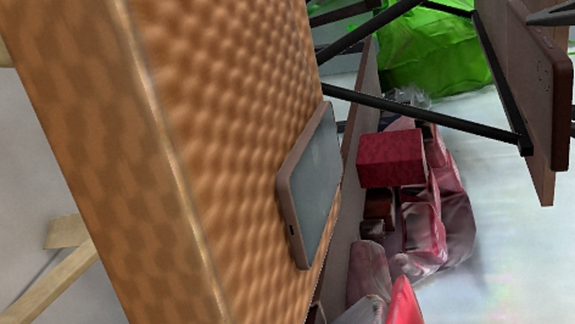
Report the depth value at the stool at (x=102, y=40). (in m)
I'd estimate 0.175 metres.
Work out how far the dark red box at (x=381, y=151) is from point (x=138, y=173). (in m)
It's about 0.750 metres.
whether the smartphone at (x=311, y=178) is farther from the viewer than point (x=91, y=11)
Answer yes or no.
Yes.
What is the distance between the camera and the dark red box at (x=381, y=151) (m)?
Roughly 0.900 metres from the viewpoint.
What's the camera's distance to point (x=199, y=46) (m)?
Point (x=199, y=46) sits about 0.225 metres away.
